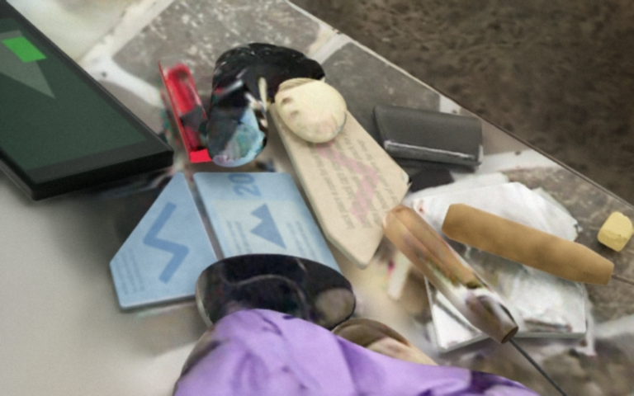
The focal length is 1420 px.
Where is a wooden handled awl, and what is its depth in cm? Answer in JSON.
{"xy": [539, 248], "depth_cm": 76.9}
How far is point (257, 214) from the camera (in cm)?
79.3
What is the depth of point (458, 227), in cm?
77.5
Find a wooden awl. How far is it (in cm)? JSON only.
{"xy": [432, 246], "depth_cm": 76.3}
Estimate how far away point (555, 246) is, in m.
0.769
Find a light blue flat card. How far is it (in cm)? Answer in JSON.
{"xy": [175, 249], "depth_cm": 77.7}
